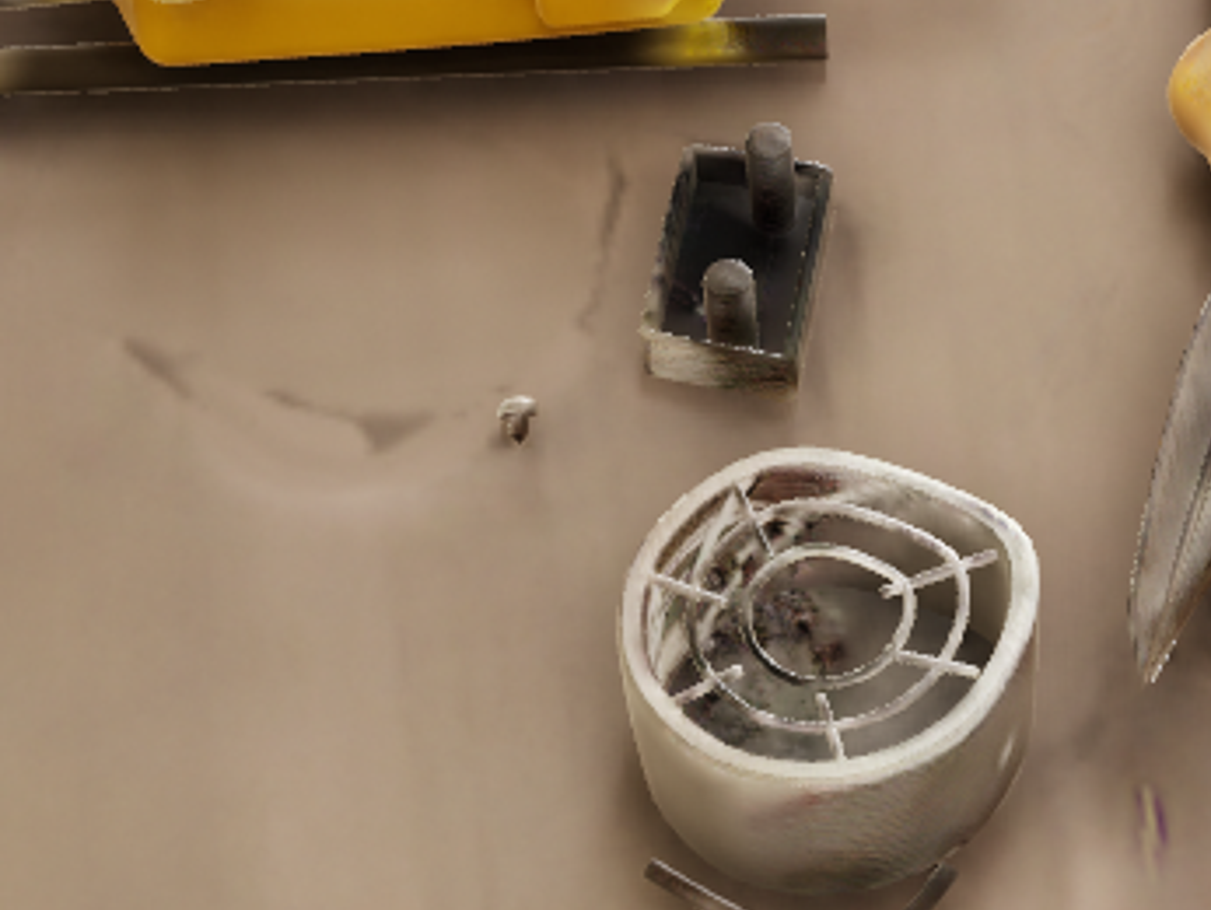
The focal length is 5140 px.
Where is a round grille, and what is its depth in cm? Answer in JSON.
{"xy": [880, 589], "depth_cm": 54.1}
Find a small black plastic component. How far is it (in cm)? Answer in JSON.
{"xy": [757, 316], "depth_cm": 56.3}
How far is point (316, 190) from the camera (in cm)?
57.8
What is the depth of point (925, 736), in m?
0.507
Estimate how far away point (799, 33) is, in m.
0.583
